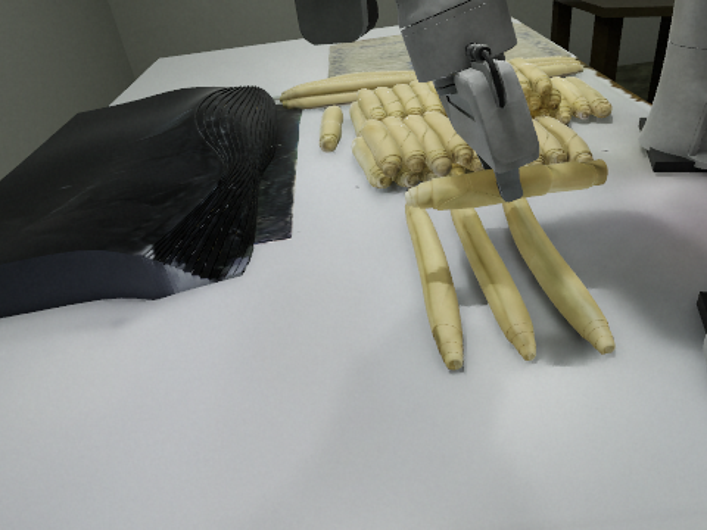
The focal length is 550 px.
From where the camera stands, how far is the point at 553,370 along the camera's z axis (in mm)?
465

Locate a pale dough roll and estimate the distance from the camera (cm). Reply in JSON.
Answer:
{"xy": [476, 189], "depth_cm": 49.4}

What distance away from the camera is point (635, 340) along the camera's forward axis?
48.1 centimetres

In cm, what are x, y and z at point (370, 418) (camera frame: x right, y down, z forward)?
(1.4, 12.6, 44.8)

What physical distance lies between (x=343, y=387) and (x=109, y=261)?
0.316 metres

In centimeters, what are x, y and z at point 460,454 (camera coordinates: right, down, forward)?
(8.0, 14.2, 40.8)

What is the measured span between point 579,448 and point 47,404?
0.464 m

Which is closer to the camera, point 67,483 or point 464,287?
point 67,483

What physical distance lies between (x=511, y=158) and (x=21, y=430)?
0.476 metres

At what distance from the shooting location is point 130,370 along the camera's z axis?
53.7 centimetres

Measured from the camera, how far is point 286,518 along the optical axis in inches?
15.11

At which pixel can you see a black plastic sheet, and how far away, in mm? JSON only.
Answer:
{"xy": [267, 231], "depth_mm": 729}

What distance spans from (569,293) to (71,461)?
45.6 centimetres

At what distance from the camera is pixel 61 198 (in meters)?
0.754

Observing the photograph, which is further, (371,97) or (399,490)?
(371,97)

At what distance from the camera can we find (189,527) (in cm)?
38.8

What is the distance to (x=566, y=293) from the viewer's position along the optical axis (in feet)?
1.667

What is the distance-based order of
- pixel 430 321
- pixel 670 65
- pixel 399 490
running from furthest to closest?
pixel 670 65 → pixel 430 321 → pixel 399 490

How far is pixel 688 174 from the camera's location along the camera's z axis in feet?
2.355
